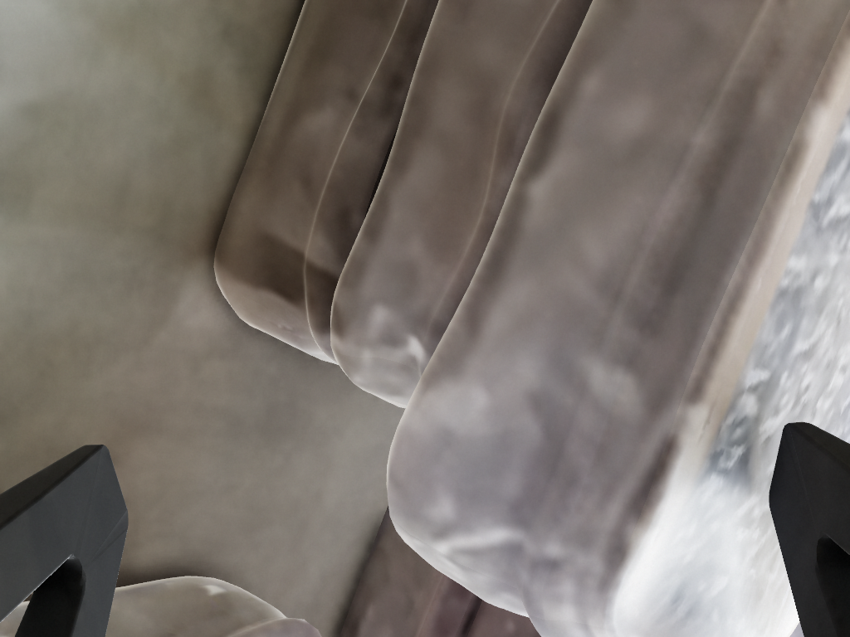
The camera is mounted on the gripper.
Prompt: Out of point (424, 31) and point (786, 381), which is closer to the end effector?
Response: Point (786, 381).

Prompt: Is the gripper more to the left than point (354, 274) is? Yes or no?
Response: No.

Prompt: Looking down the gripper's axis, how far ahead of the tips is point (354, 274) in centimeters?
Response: 4.7 centimeters.

